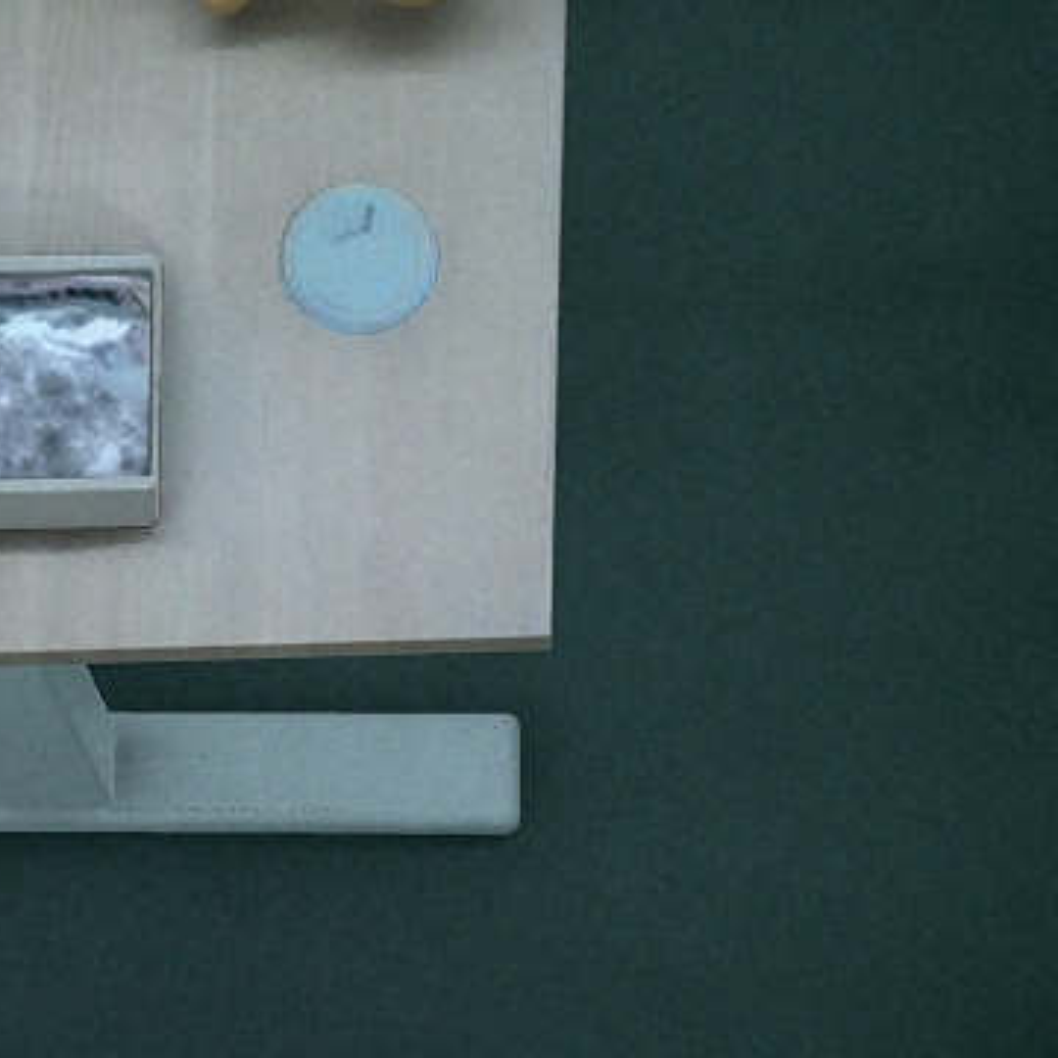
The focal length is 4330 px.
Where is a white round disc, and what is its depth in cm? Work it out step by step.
Pixel: (380, 251)
Opposite edges: (288, 222), (429, 293)
Size in pixels = sqrt((429 - 288)^2 + (293 - 222)^2) = 158 px
Real size: about 7.5 cm
Depth = focal length * real size / size in pixels = 4330 * 7.5 / 158 = 205.5 cm
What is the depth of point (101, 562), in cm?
200.2
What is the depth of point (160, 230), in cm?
204.1
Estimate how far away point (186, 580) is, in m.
2.00
